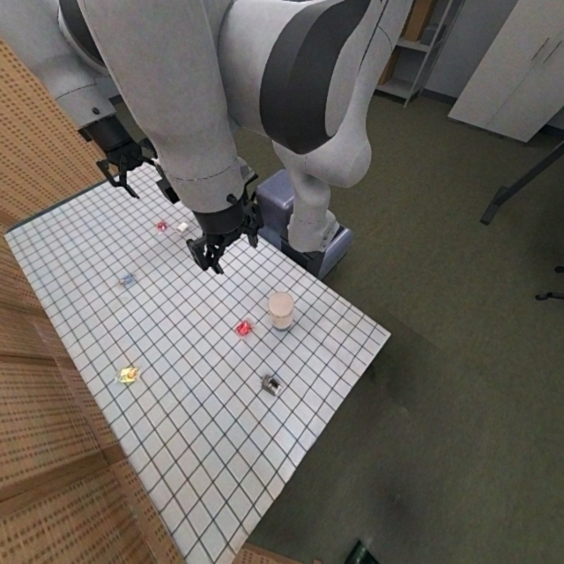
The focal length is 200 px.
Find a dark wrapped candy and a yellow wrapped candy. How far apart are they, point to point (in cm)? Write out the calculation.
Dark wrapped candy: at (277, 387), depth: about 54.0 cm
Yellow wrapped candy: at (136, 374), depth: about 56.0 cm
Offset across the image: about 40.6 cm
Depth offset = 56.0 - 54.0 = 2.0 cm
Straight-line distance = sqrt(offset across the image^2 + depth offset^2) = sqrt(40.6^2 + 2.0^2) = 40.6 cm
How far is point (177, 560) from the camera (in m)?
0.675
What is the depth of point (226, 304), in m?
0.658
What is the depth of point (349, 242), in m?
1.263
